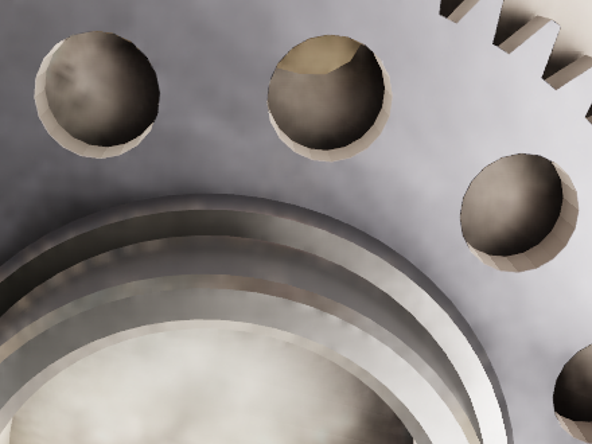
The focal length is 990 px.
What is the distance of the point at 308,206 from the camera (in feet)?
0.33

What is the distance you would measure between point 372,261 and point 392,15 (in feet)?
0.08

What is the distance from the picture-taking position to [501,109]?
0.326 feet

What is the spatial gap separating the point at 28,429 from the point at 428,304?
48mm

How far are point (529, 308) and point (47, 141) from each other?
0.171ft

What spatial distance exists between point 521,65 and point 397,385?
3.4 centimetres

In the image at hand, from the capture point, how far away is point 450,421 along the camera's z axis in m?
0.09

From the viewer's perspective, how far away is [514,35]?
0.335 ft

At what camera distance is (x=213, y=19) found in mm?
95

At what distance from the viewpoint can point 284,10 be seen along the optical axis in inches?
3.76

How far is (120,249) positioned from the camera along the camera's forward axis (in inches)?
3.80

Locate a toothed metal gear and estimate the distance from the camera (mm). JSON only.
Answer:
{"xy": [108, 226], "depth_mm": 96}

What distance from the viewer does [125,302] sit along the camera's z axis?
0.290ft

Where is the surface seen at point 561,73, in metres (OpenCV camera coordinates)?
(0.027, -0.015, 0.103)

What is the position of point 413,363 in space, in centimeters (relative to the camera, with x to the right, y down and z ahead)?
(1.1, 1.3, 9.2)
